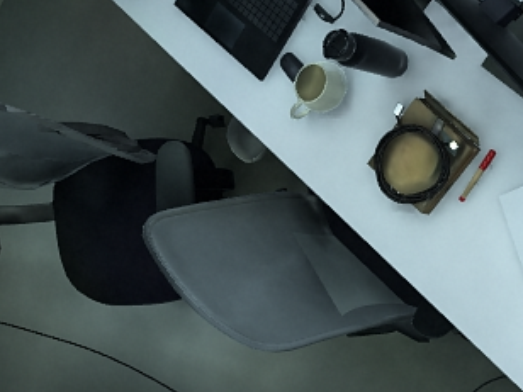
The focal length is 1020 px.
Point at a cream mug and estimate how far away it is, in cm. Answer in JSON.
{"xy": [313, 90], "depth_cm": 229.8}
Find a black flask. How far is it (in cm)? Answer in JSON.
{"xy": [371, 51], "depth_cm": 213.1}
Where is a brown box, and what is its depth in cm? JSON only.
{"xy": [430, 109], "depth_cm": 222.4}
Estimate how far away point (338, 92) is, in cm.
230.8
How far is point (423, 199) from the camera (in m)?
2.226
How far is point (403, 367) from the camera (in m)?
3.168
